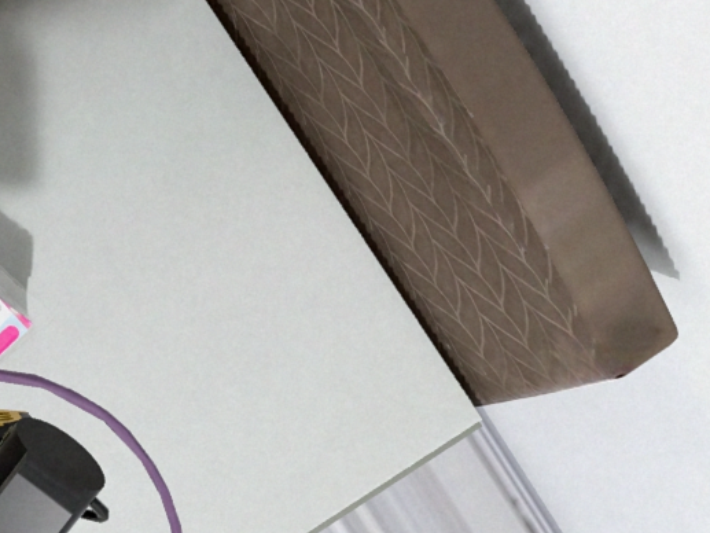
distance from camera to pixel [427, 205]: 1.93 m
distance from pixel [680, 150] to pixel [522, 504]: 1.13 m
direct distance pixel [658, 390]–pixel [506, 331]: 0.24 m
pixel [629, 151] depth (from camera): 1.85 m
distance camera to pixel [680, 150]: 1.75 m
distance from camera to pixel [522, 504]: 2.84 m
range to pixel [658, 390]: 2.15 m
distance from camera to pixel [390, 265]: 2.02 m
